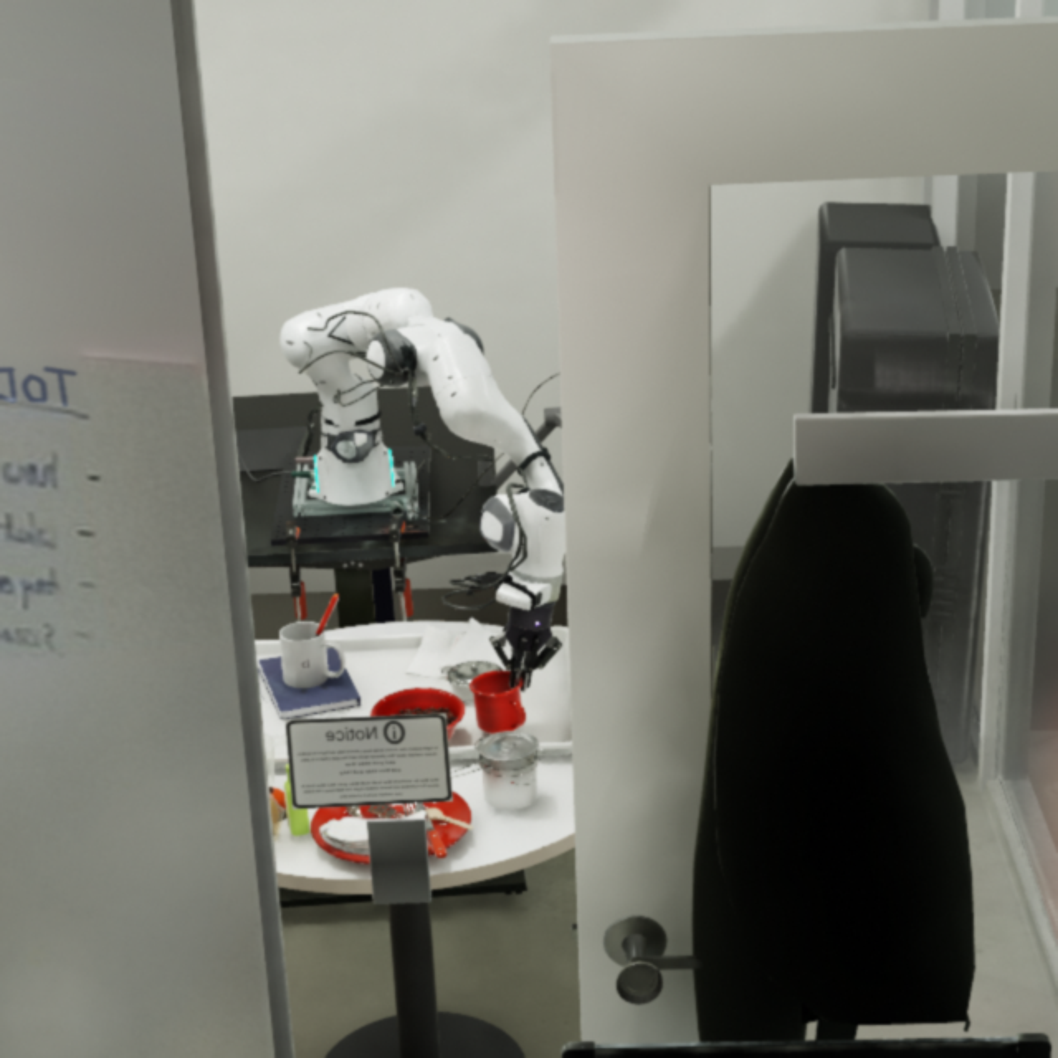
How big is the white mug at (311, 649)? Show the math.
Real size ≈ 12.0 cm
Edges: (309, 621), (315, 685)
Size in pixels = sqrt((315 - 309)^2 + (685 - 621)^2) = 64 px
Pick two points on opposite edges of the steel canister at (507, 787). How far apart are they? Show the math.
Real size ≈ 8.8 cm
Edges: (484, 791), (537, 783)
Size in pixels = sqrt((537 - 484)^2 + (791 - 783)^2) = 54 px
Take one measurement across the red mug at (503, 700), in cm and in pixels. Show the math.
Real size ≈ 7.9 cm
Edges: (474, 704), (520, 699)
Size in pixels = sqrt((520 - 474)^2 + (704 - 699)^2) = 46 px
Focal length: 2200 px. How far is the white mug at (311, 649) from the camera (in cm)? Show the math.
Depth = focal length * real size / size in pixels = 2200 * 12.0 / 64 = 412.5 cm
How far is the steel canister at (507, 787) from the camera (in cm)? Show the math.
Depth = focal length * real size / size in pixels = 2200 * 8.8 / 54 = 358.5 cm
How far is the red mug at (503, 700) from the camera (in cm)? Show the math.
Depth = focal length * real size / size in pixels = 2200 * 7.9 / 46 = 377.8 cm
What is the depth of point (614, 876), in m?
2.747
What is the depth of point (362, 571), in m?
4.321
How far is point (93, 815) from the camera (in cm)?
262.0
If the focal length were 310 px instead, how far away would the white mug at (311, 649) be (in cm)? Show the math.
Depth = focal length * real size / size in pixels = 310 * 12.0 / 64 = 58.1 cm
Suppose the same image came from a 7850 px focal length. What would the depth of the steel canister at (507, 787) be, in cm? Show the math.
Depth = focal length * real size / size in pixels = 7850 * 8.8 / 54 = 1279.3 cm
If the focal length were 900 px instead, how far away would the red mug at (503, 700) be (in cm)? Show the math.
Depth = focal length * real size / size in pixels = 900 * 7.9 / 46 = 154.6 cm
